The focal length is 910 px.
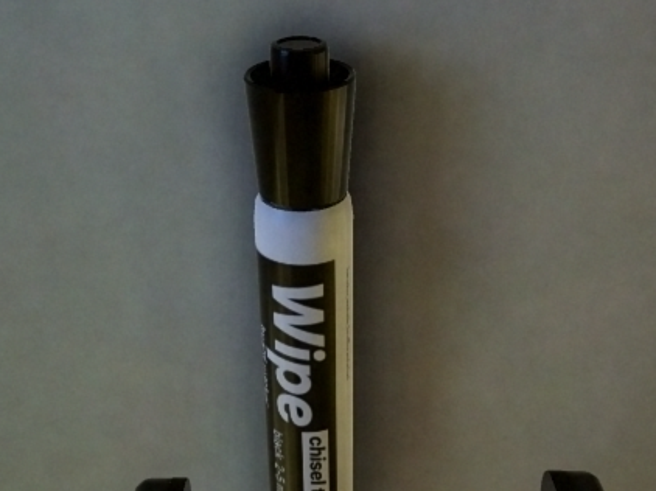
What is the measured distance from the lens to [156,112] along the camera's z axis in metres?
0.171

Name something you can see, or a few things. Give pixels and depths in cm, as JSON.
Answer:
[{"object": "dry-erase marker", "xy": [319, 286], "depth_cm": 16.9}]

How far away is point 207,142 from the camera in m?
0.175

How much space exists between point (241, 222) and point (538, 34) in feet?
0.221

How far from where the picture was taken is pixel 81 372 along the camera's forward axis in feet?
0.651

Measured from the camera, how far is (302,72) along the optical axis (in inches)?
6.02

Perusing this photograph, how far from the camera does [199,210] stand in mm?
181

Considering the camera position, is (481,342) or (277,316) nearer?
(277,316)

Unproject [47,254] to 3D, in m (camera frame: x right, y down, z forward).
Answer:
(-0.057, 0.002, 0.184)

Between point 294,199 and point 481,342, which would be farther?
point 481,342

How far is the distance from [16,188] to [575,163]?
0.360 ft

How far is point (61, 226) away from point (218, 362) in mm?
45

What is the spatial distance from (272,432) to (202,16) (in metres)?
0.085

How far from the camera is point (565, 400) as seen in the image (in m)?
0.208

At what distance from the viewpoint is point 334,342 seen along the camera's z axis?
0.176m

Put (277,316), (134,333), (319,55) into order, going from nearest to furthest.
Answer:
(319,55)
(277,316)
(134,333)

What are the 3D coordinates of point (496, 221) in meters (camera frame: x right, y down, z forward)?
(0.034, -0.005, 0.185)

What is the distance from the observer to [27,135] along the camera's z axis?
0.172 meters
